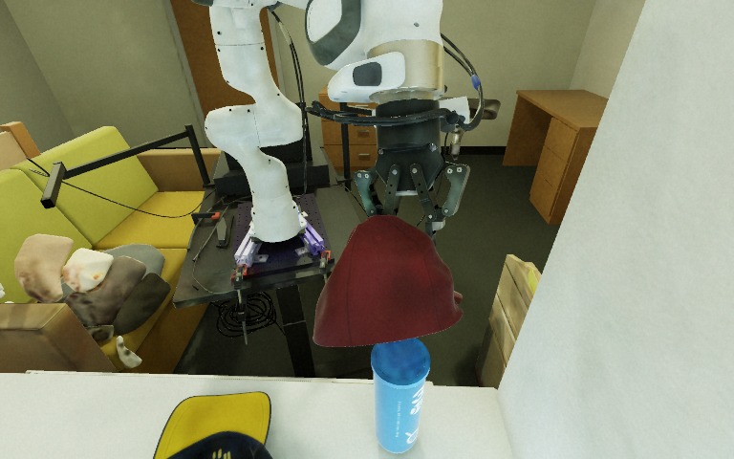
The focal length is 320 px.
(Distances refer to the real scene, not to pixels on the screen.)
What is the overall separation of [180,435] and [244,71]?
72.7 cm

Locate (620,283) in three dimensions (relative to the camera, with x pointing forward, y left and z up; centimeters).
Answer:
(29.2, -23.0, -4.9)

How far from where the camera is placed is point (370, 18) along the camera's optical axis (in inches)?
13.46

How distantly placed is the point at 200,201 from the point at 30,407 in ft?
5.050

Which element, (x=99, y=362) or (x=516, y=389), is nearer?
(x=516, y=389)

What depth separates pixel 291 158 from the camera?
1.432 metres

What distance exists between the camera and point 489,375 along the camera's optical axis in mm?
1297

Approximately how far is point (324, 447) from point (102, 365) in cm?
96.9

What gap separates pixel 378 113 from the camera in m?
0.361

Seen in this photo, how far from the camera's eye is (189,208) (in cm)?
192.1

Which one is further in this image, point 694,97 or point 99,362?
point 99,362

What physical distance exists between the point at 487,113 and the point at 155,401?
0.890m

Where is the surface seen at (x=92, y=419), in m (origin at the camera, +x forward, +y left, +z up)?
(0.583, 0.497, -0.343)

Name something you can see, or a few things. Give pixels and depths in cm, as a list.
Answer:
- maroon cap (408, 301): 30.3 cm

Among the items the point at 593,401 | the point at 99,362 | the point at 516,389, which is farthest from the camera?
the point at 99,362

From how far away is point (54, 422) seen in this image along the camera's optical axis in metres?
0.581

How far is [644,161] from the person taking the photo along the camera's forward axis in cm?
26.7

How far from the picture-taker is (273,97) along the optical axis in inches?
31.44
